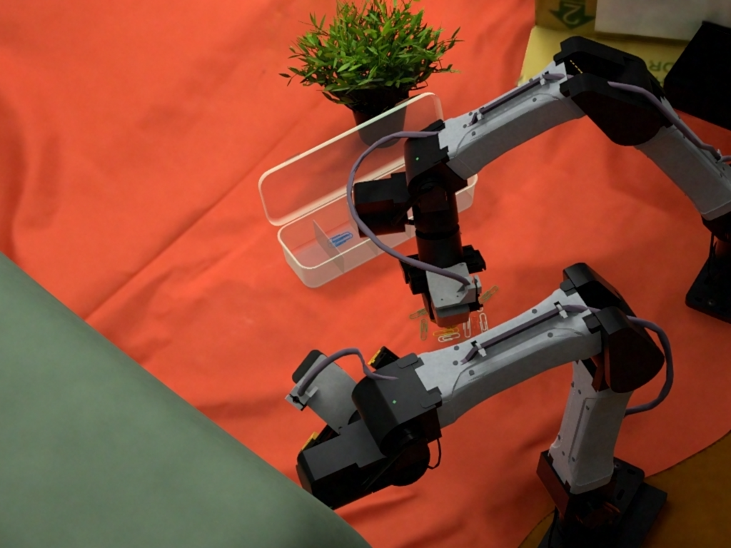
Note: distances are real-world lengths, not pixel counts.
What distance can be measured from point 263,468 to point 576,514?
573 millimetres

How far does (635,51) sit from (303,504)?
130.3 centimetres

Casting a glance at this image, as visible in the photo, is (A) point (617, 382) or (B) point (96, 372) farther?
(A) point (617, 382)

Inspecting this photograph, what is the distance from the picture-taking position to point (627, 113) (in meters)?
1.924

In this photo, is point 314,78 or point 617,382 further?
point 314,78

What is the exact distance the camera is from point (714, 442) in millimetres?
2079

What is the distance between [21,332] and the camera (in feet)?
4.841

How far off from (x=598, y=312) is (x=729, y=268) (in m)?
0.636

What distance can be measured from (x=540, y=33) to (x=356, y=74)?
398 mm

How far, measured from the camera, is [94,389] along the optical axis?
1.434 m

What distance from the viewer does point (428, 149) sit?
2.009 m

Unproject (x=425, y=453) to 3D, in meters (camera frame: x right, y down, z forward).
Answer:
(0.057, 0.173, 1.611)

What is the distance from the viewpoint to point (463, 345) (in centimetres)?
162.3

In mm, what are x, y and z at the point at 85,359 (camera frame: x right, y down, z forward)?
(-245, 75, 1464)

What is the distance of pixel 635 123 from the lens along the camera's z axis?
193.7 centimetres

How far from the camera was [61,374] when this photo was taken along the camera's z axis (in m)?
1.443

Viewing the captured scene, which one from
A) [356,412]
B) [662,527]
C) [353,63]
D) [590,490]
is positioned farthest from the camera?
[353,63]
